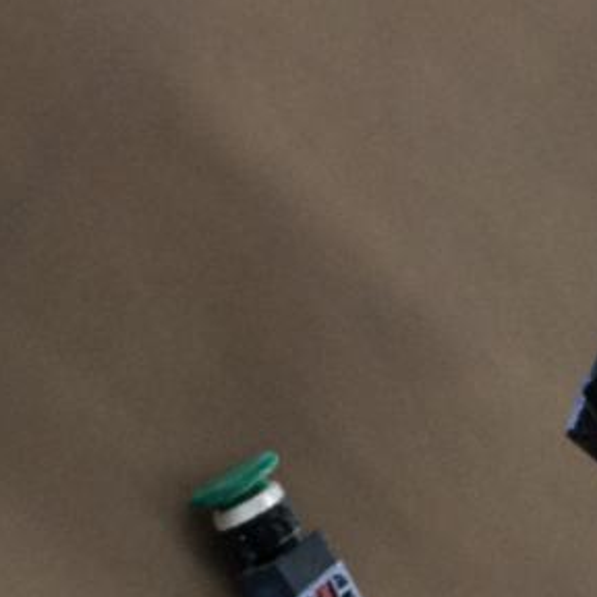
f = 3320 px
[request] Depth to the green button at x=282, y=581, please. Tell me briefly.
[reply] Looks like 1.28 m.
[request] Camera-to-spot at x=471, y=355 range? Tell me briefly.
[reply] Looks like 1.45 m.
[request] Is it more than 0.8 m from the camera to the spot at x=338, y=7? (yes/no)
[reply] Yes.
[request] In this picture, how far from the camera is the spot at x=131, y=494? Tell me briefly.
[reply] 1.29 m from the camera.
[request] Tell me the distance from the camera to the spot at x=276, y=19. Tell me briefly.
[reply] 1.47 m from the camera.
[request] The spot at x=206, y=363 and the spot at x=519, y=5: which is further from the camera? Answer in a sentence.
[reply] That would be the spot at x=519, y=5.
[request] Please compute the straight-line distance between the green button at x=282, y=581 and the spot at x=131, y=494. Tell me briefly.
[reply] About 0.07 m, straight-line.
